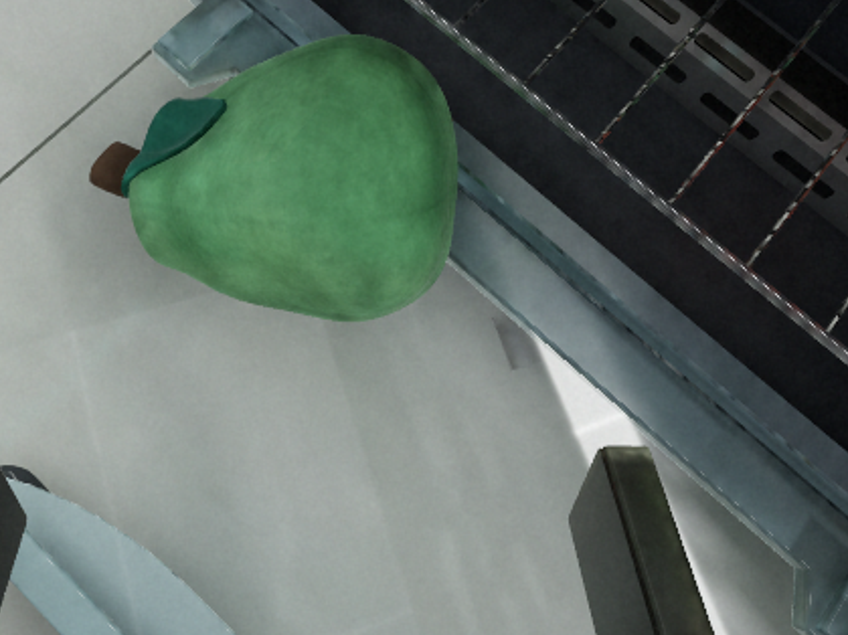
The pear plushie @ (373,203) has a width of seventy-nine millimetres.
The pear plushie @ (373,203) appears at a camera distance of one hundred fifty-three millimetres.
